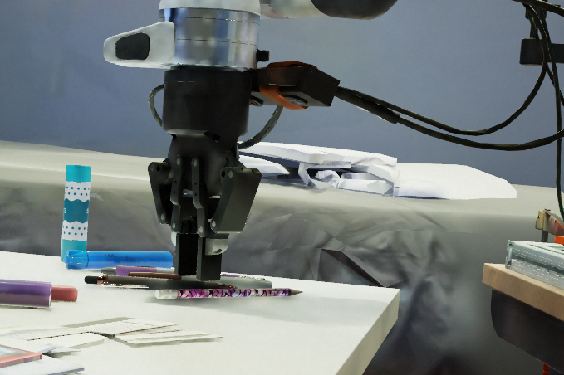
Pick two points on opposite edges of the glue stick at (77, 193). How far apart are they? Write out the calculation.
True span ≈ 7.9 cm
Edges: (74, 240), (79, 165)
Apparent span = sqrt((79 - 74)^2 + (240 - 165)^2) = 75 px
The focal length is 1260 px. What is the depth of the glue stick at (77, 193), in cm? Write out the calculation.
Depth = focal length * true span / apparent span = 1260 * 7.9 / 75 = 132.7 cm
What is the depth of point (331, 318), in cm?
104.0
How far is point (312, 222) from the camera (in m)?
2.549
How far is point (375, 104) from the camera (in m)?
1.128
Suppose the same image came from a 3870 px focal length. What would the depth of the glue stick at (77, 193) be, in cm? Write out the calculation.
Depth = focal length * true span / apparent span = 3870 * 7.9 / 75 = 407.6 cm
